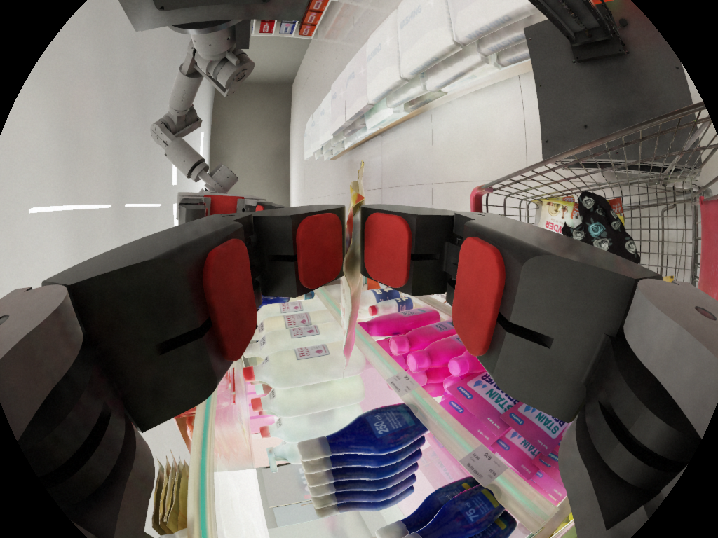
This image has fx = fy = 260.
Can you tell how far the white bottle near (283,365) is from the camera? No need to be exact. -> 0.49 m
I'd like the distance from the camera to the large blue bottle near (393,431). No need to be exact. -> 0.31 m
Of the two, the shopping cart near (475,202) and pixel (501,359), which is closest to the camera? -> pixel (501,359)
0.027 m: is pixel (205,326) farther than that from the camera? (yes/no) -> yes
Would you say pixel (419,354) sits under 1.3 m away from the camera? (yes/no) -> yes
